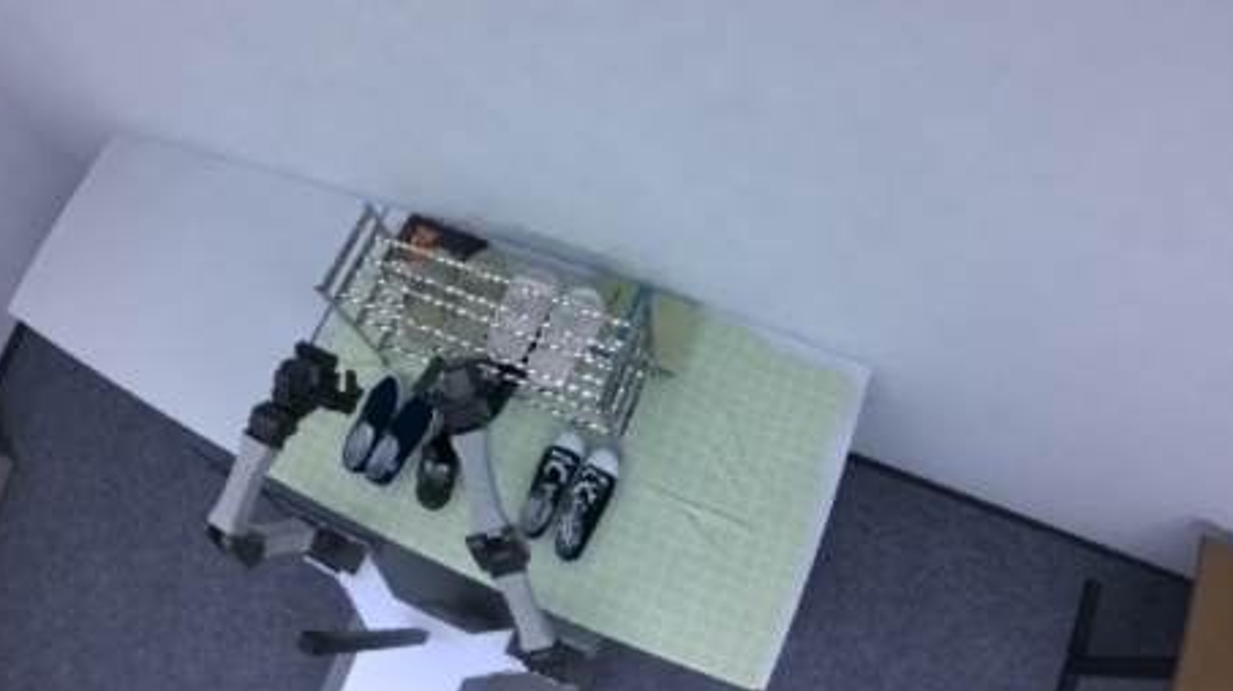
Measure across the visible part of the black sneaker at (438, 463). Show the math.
Actual size ~ 18.1 cm
Opposite edges: (438, 429), (438, 508)
Apparent size = 508 - 429 = 79 px
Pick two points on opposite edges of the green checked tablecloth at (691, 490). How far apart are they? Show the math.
Actual size ~ 78.3 cm
Opposite edges: (630, 644), (754, 335)
Apparent size = sqrt((754 - 630)**2 + (644 - 335)**2) = 333 px
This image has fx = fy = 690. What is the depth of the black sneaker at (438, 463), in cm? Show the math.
Depth = focal length * actual size / apparent size = 690 * 18.1 / 79 = 158.1 cm
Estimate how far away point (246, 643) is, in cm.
219.8
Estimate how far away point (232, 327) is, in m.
1.786
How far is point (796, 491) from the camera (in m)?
1.493
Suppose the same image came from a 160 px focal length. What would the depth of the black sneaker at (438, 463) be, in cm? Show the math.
Depth = focal length * actual size / apparent size = 160 * 18.1 / 79 = 36.7 cm
